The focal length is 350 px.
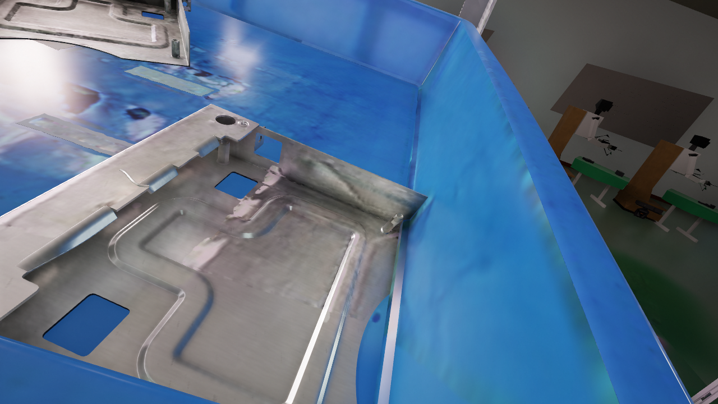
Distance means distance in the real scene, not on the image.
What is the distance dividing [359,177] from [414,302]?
0.064 meters

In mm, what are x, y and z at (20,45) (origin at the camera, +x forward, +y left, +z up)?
(189, 183, 84)

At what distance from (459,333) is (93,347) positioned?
0.094 metres

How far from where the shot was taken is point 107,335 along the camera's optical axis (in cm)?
9.4

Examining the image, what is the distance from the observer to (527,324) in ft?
0.208

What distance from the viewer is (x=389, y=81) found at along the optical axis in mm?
323

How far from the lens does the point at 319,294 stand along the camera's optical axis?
0.123 m

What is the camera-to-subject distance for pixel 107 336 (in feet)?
0.307

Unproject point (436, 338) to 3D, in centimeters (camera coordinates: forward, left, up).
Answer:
(9.0, -2.0, -3.5)

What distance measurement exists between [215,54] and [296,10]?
10.6cm

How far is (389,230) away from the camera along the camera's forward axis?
6.21 inches

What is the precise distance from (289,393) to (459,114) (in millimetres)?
140

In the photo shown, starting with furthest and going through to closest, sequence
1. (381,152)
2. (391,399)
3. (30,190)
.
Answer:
(381,152)
(30,190)
(391,399)

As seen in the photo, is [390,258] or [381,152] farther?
[381,152]

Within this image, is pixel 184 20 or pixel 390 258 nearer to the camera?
pixel 390 258

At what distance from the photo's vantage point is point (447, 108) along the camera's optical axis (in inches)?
7.85

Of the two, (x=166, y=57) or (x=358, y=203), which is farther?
(x=166, y=57)

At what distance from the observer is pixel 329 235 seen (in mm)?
147

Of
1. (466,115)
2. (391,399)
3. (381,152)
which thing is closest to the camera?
(391,399)

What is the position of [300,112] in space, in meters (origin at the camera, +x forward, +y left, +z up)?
(0.225, 0.038, 0.058)

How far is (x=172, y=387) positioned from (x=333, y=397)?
0.138 ft

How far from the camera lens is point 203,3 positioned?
33.0 centimetres

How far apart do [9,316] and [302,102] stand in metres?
0.183
